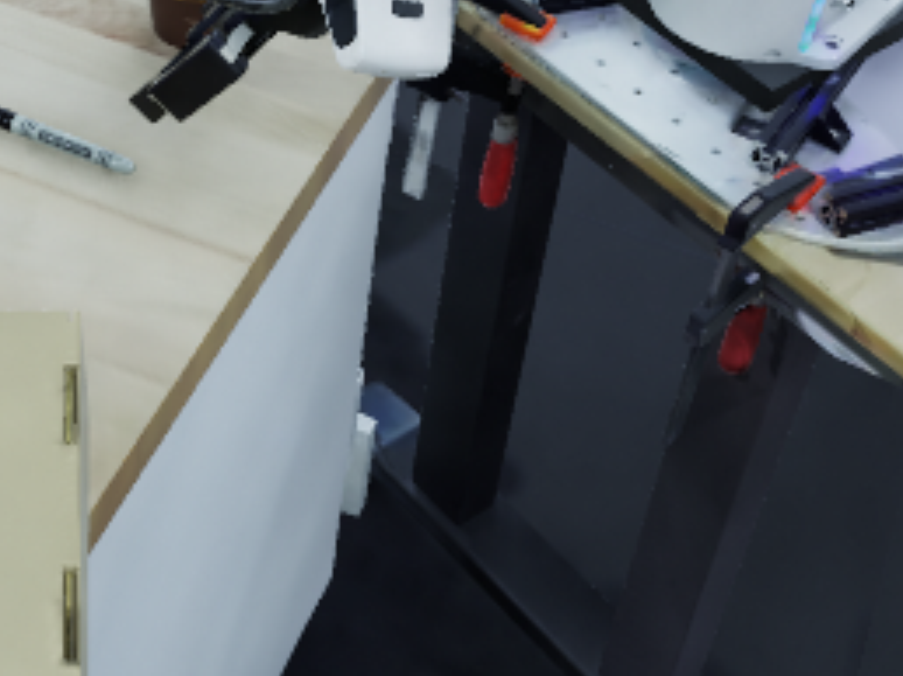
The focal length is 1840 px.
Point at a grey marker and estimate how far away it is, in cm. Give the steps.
Location: (103, 159)
Edge pixels: (11, 121), (136, 171)
Size in pixels = √((136 - 11)² + (171 - 121)²) = 135 px
Real size ≈ 8.9 cm
Depth = focal length × real size / size in pixels = 1840 × 8.9 / 135 = 121.3 cm
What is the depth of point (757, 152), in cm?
133.5
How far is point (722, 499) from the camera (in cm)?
152.6
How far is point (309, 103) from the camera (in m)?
1.212
